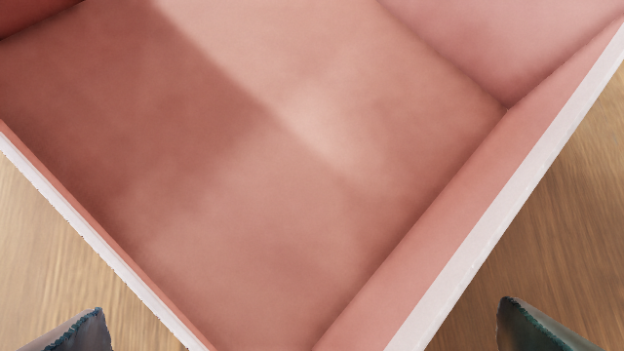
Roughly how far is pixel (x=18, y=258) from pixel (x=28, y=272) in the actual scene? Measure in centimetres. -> 0.7 centimetres
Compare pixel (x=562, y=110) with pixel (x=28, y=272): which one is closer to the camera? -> pixel (x=562, y=110)
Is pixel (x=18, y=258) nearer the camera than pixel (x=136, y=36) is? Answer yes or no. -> yes
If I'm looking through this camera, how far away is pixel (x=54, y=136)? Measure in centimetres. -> 16.2 centimetres
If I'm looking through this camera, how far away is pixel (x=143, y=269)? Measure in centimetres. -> 14.8 centimetres
